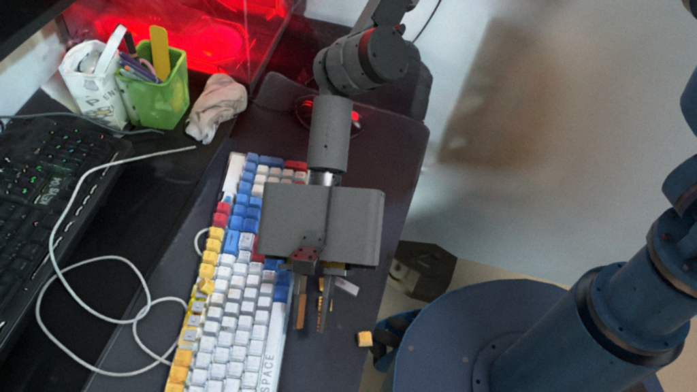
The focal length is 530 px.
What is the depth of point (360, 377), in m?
0.620
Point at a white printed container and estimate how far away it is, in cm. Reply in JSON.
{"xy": [83, 62], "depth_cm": 76.5}
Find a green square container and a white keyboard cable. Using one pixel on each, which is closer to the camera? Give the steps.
Green square container: at (139, 106), depth: about 79.0 cm
White keyboard cable: at (134, 330), depth: about 62.0 cm
Compare the depths: 62.0 < 79.0
Closer: white keyboard cable
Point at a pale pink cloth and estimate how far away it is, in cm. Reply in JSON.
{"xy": [222, 88], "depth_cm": 83.8}
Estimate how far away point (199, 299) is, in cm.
63.6
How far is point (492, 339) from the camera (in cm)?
112.6
